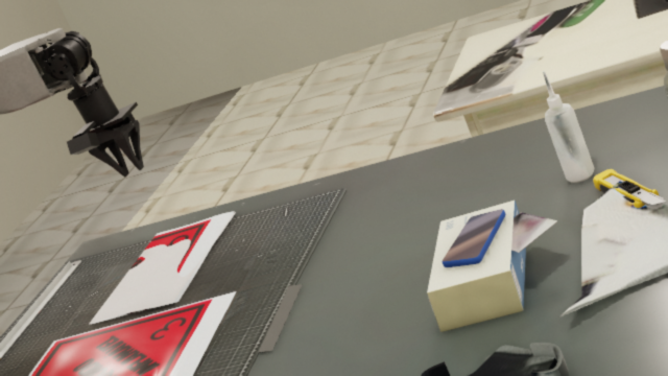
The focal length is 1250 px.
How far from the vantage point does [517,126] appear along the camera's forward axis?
2.128m

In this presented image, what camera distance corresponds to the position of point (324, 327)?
1.732m

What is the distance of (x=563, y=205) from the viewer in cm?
178.4

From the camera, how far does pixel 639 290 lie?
149.3 cm

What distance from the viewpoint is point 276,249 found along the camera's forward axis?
80.75 inches

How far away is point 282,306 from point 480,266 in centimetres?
37.8

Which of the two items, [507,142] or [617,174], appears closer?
[617,174]

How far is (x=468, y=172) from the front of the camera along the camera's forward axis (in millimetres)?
2030

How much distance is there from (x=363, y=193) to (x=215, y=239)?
10.92 inches

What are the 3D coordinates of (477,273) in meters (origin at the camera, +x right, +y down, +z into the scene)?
(0.180, 0.107, 1.564)

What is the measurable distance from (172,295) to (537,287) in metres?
0.683

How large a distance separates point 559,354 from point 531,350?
50 mm

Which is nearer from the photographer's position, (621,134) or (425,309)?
(425,309)

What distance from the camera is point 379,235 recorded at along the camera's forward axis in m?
1.942

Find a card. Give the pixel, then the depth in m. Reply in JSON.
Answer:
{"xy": [523, 221], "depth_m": 1.645}

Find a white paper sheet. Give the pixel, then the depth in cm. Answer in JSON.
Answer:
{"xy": [627, 259], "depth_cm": 156.2}

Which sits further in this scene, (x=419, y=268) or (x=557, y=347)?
(x=419, y=268)

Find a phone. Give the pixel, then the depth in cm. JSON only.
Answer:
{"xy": [477, 232], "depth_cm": 164.6}

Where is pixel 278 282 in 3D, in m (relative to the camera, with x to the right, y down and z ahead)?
(-0.086, 0.146, 1.926)

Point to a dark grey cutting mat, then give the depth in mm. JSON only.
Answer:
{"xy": [273, 261], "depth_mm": 2007}

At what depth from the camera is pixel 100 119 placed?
6.656ft

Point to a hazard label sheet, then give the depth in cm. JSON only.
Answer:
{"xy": [157, 271], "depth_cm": 215.8}
